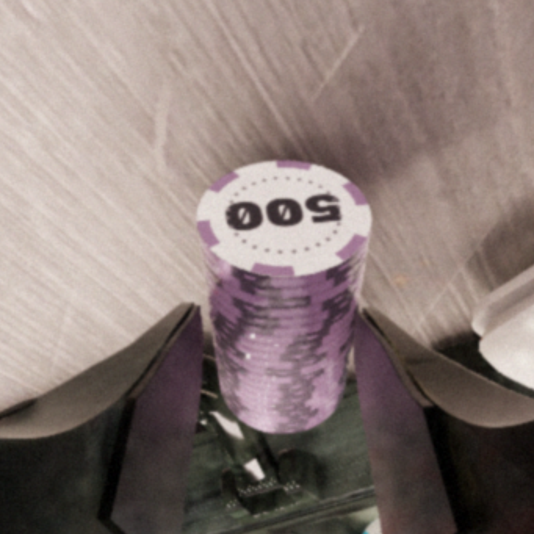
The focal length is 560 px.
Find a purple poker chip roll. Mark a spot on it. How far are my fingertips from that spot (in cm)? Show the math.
Where the fingertips would meet: pixel (281, 299), depth ≈ 14.3 cm
Purple poker chip roll: pixel (292, 285), depth ≈ 11.4 cm
Ahead = object depth - fingertip depth = 11.4 - 14.3 = -2.9 cm
Right of the fingertips ≈ 0.3 cm
Down from the fingertips ≈ -0.4 cm
Total distance = √(ahead² + right² + down²) = √((-2.9)² + 0.3² + (-0.4)²) = 2.9 cm
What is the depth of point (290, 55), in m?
0.13
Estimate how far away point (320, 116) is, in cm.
14.7
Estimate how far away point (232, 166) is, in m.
0.15
